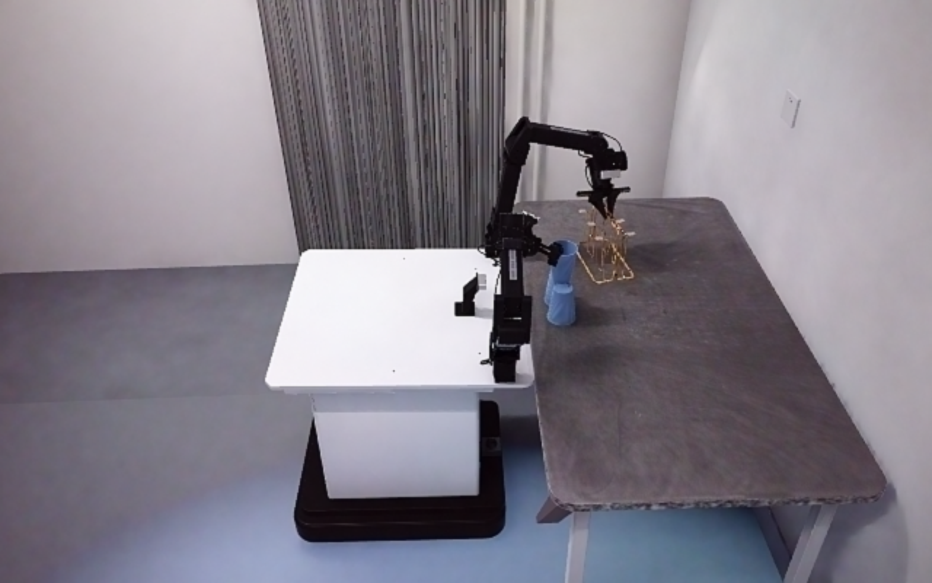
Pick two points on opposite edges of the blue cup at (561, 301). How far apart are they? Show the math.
Physical size ≈ 12.3 cm
Edge pixels: (561, 284), (561, 326)
Apparent size = 326 − 284 = 42 px
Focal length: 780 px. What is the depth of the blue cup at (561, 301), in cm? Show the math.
Distance = focal length × physical size / apparent size = 780 × 12.3 / 42 = 228.4 cm
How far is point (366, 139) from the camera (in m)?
3.413
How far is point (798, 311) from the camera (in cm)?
226.3
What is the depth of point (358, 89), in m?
3.282
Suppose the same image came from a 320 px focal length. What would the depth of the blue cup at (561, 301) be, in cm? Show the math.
Distance = focal length × physical size / apparent size = 320 × 12.3 / 42 = 93.7 cm
